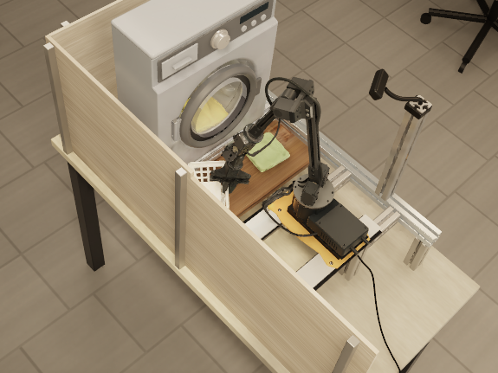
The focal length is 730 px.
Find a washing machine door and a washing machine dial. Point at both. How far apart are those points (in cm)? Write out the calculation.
Washing machine door: pixel (198, 119), depth: about 178.9 cm
Washing machine dial: pixel (219, 40), depth: about 163.5 cm
Difference in the image plane: about 18.1 cm
Depth difference = 178.9 - 163.5 = 15.4 cm
Total distance = sqrt(difference in the image plane^2 + depth difference^2) = sqrt(18.1^2 + 15.4^2) = 23.8 cm
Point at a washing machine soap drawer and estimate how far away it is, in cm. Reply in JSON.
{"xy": [174, 61], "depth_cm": 158.2}
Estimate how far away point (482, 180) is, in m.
3.17
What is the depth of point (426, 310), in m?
1.94
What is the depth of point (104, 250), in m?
2.76
